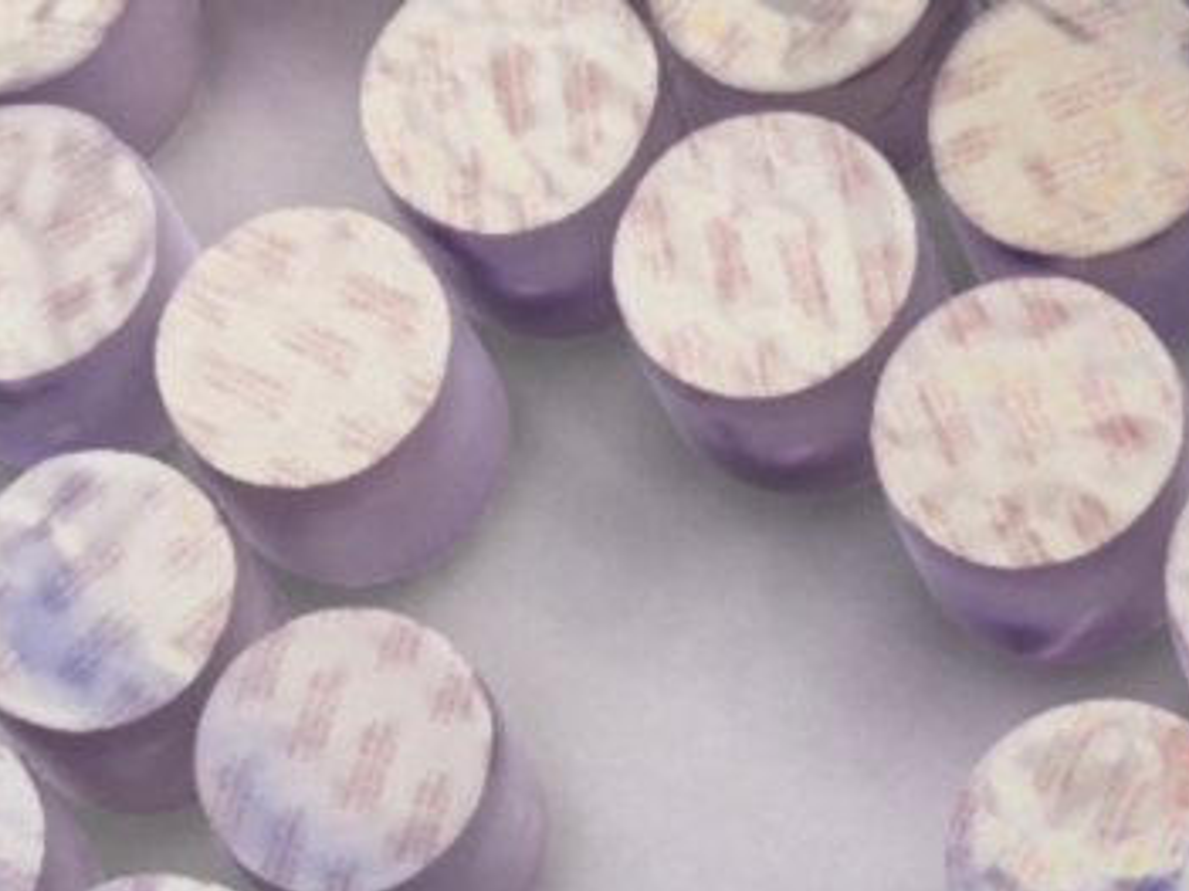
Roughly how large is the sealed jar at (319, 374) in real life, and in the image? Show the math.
True size ≈ 8.1 cm
Endpoints: (227, 235), (440, 555)
Size in pixels = √((440 - 227)² + (555 - 235)²) = 384 px
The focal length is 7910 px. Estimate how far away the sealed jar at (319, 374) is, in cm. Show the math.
Distance from the camera = focal length · true size / size in pixels = 7910 · 8.1 / 384 = 166.9 cm
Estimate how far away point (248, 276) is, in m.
1.62
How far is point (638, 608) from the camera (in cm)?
164.1
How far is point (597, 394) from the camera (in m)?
1.66
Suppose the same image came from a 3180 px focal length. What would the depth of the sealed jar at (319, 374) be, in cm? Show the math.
Distance from the camera = focal length · true size / size in pixels = 3180 · 8.1 / 384 = 67.1 cm
